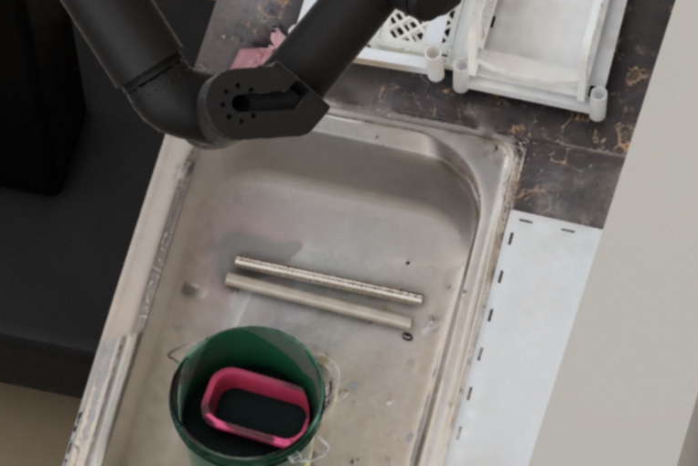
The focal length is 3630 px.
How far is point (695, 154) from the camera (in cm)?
288.9
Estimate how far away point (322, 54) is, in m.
3.97
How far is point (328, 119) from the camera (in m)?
4.39
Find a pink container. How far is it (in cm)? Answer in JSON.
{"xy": [263, 388], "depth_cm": 420.7}
